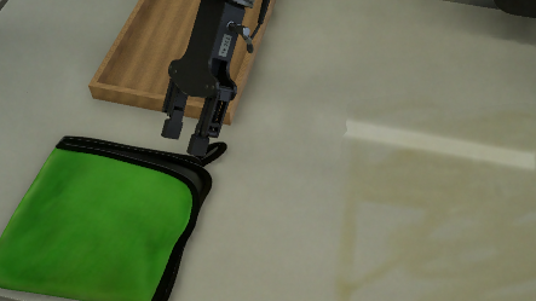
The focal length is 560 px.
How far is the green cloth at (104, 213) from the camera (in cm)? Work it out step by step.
Real size ≈ 20.1 cm
Edge pixels: (23, 197), (192, 231)
Size in the image = √((192 − 23)² + (231 − 197)²) = 172 px
Distance from the camera = focal length × real size ÷ size in the image = 560 × 20.1 ÷ 172 = 65.4 cm
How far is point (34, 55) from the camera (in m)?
0.792
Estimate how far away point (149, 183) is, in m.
0.669
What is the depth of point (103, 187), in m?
0.661
